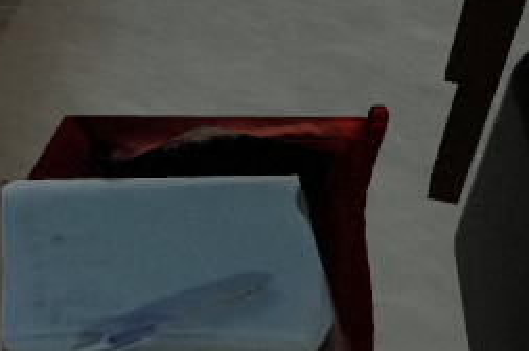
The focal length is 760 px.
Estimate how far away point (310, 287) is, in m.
0.481
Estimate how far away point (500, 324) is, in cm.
62.8
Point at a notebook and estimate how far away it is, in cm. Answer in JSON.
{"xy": [208, 270], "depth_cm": 48.9}
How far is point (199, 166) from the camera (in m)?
0.567
